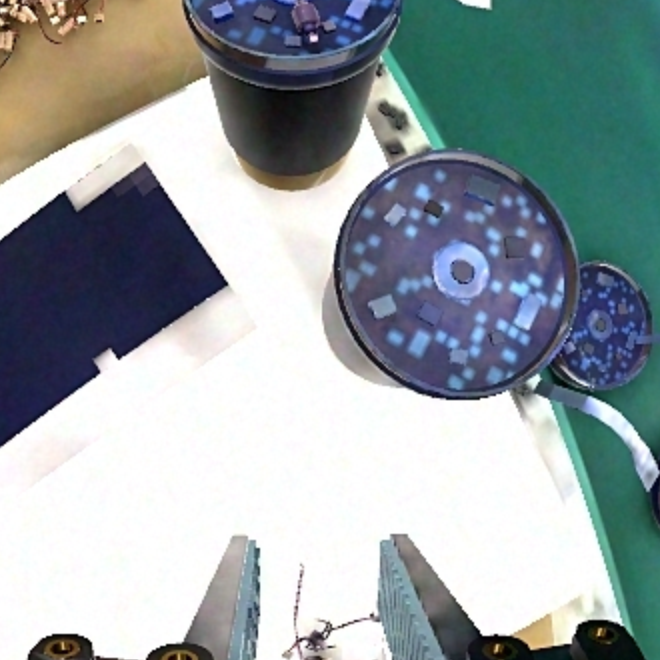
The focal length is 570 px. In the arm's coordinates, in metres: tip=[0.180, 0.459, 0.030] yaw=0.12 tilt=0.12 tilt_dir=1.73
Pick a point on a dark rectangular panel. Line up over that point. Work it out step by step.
Dark rectangular panel: pixel (23, 323)
Going straight down, the gripper lands at: (308, 499)
Gap right in the image ≈ -0.130 m
Gap up in the image ≈ 0.079 m
Image right, in the arm's axes = (cos(yaw), sin(yaw)) = (cos(0.12), sin(0.12)) = (0.993, 0.120)
Image up, in the arm's axes = (-sin(yaw), cos(yaw)) = (-0.120, 0.993)
Move = gap right × image right + gap up × image up = -0.130 × (0.993, 0.120) + 0.079 × (-0.120, 0.993) = (-0.139, 0.063) m
New position = tip + move = (0.180, 0.459) + (-0.139, 0.063) = (0.041, 0.522) m
Distance to move = √((-0.139)² + 0.063²) = 0.153 m
Lined up before the move (within 0.02 m)? 0.153 ≥ 0.02, so no
